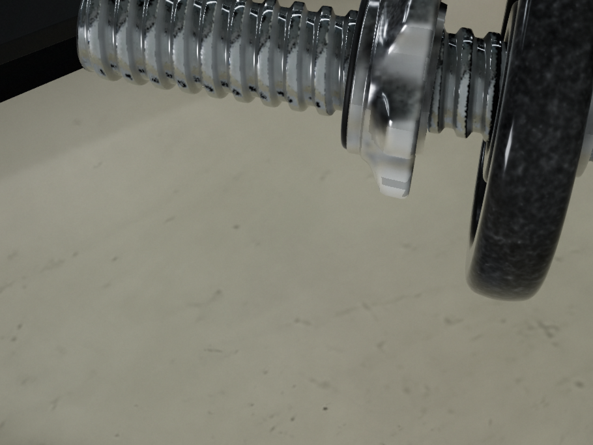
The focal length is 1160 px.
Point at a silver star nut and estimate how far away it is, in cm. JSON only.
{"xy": [379, 103], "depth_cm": 24.3}
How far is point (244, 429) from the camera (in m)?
0.45
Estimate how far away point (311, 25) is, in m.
0.26
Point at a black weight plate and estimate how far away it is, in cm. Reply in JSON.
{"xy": [516, 157], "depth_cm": 22.0}
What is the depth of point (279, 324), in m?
0.47
